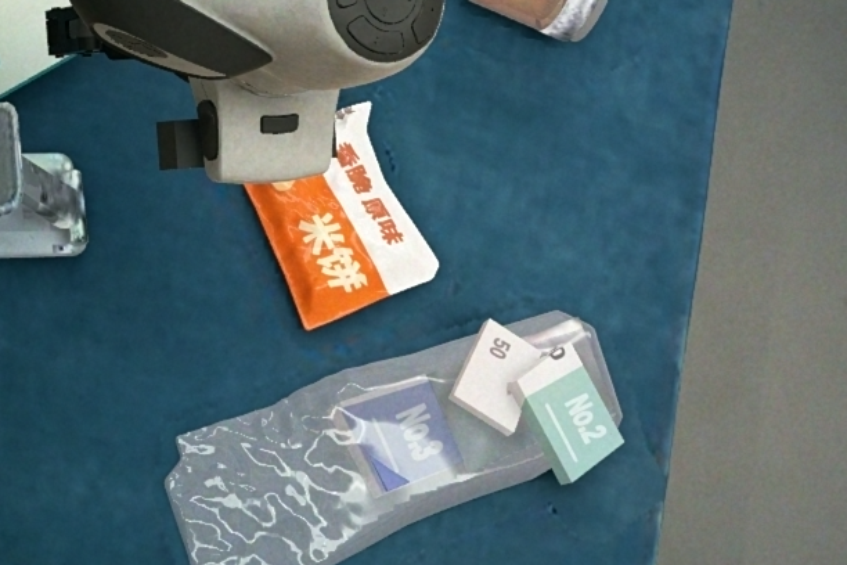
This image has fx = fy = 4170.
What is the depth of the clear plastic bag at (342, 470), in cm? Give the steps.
Physical size ≈ 20.1 cm
Opposite edges: (181, 535), (478, 416)
Apparent size = √((478 - 181)² + (535 - 416)²) = 320 px
Distance from the camera = focal length × physical size / apparent size = 4170 × 20.1 / 320 = 261.9 cm
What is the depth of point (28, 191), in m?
2.430
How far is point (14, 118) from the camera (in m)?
2.385
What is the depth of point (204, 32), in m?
1.997
